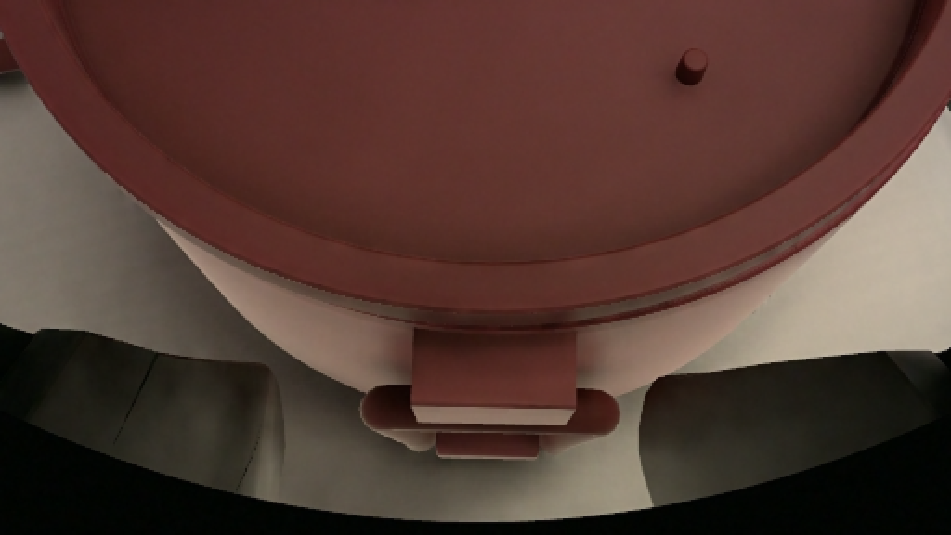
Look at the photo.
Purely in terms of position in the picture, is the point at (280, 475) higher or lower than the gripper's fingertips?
The point at (280, 475) is lower in the picture.
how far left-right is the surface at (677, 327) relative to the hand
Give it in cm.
About 2.8 cm right.
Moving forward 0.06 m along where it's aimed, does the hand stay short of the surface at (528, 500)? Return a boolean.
False
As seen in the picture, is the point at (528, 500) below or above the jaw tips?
The point at (528, 500) appears below the jaw tips in the picture.
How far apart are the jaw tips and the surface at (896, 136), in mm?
59 mm, roughly.
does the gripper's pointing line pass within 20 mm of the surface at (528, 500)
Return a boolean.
False
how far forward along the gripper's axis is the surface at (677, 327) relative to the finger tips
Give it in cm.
It's 1.3 cm.
